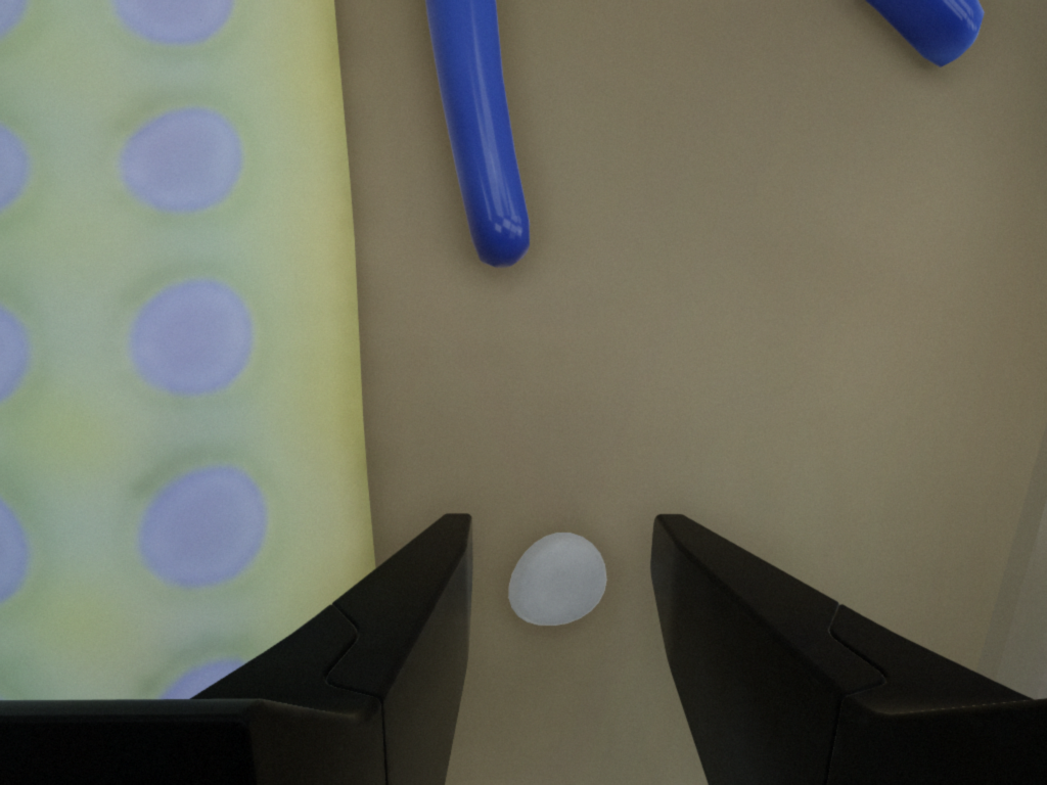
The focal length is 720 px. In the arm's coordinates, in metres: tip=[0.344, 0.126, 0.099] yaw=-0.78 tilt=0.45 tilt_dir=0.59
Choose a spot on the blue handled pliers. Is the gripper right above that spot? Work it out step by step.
Blue handled pliers: pixel (452, 25)
Going straight down, the gripper lands at: (558, 545)
Offset right in the image: about -0.019 m
Offset up in the image: about 0.083 m
Image right, in the arm's axes = (cos(yaw), sin(yaw)) = (cos(-0.78), sin(-0.78)) = (0.711, -0.703)
Image up, in the arm's axes = (-sin(yaw), cos(yaw)) = (0.703, 0.711)
Move = offset right * image right + offset up * image up = -0.019 * (0.711, -0.703) + 0.083 * (0.703, 0.711) = (0.045, 0.072) m
Goal = tip + move = (0.344, 0.126) + (0.045, 0.072) = (0.389, 0.198) m
Distance to move = sqrt(0.045^2 + 0.072^2) = 0.085 m
Lined up (within 0.02 m)? 0.085 >= 0.02, so no
